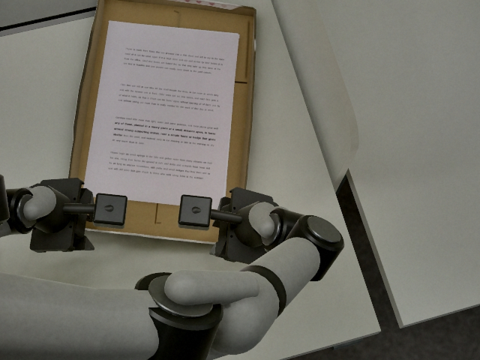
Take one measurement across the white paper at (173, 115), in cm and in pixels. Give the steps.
Actual size ≈ 21.1 cm
Opposite edges: (95, 108), (230, 121)
Size in pixels = sqrt((230 - 95)^2 + (121 - 108)^2) = 136 px
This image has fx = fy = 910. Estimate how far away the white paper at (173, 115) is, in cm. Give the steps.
Distance = focal length * actual size / size in pixels = 910 * 21.1 / 136 = 141.2 cm
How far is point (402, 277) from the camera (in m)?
1.371
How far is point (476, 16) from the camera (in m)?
1.532
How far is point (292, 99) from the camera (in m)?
1.456
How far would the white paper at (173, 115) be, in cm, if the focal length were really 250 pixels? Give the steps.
Distance = focal length * actual size / size in pixels = 250 * 21.1 / 136 = 38.8 cm
